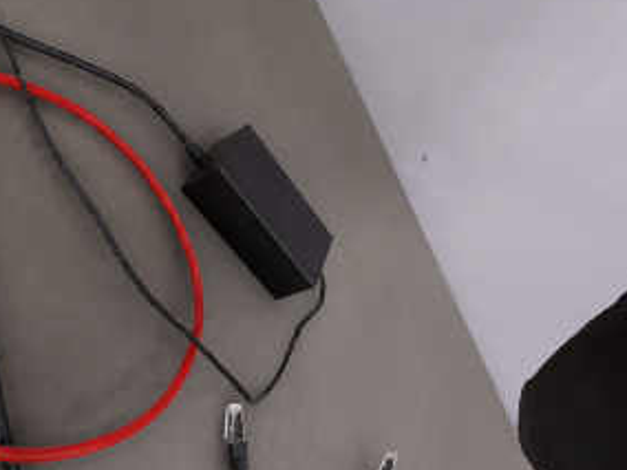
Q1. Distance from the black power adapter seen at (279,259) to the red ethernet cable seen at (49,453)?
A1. 195 mm

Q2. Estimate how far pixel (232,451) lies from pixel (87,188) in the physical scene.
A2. 167 mm

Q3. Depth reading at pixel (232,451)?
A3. 319 mm

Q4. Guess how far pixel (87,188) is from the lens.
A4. 312 mm

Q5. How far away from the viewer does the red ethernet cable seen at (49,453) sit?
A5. 223 mm

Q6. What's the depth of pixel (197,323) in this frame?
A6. 313 mm

